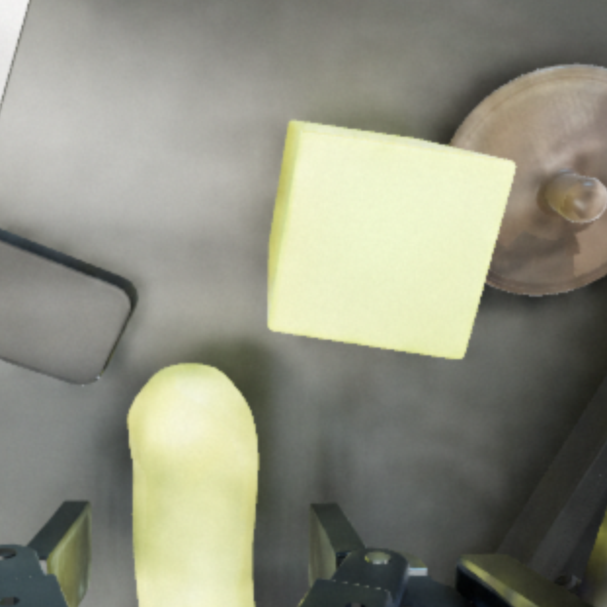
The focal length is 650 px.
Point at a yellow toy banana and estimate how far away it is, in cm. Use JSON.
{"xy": [209, 570], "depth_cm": 14.9}
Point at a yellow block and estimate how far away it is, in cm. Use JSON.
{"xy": [364, 235], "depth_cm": 9.1}
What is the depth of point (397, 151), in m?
0.088
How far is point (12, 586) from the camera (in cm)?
9.6
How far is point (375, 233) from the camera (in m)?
0.091
